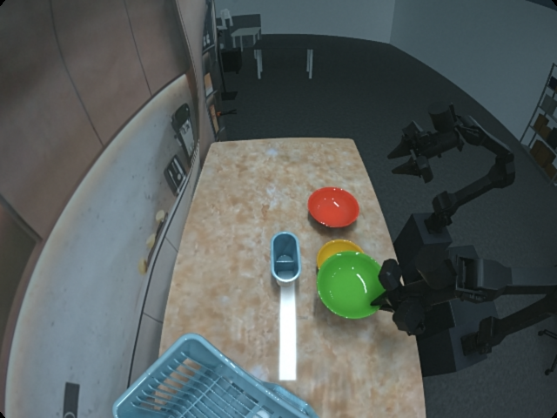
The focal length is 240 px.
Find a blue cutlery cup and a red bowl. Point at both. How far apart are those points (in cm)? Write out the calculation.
Blue cutlery cup: at (285, 240), depth ≈ 66.2 cm
Red bowl: at (338, 201), depth ≈ 81.5 cm
Offset across the image ≈ 22.4 cm
Depth offset = 81.5 − 66.2 = 15.3 cm
Total distance = √(offset across the image² + depth offset²) = √(22.4² + 15.3²) = 27.1 cm
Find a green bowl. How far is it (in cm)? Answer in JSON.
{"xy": [351, 270], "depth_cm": 57.1}
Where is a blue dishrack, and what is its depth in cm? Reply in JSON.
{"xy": [220, 387], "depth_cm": 41.5}
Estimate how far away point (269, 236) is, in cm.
75.3
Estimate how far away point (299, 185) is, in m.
0.898
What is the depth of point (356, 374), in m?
0.471
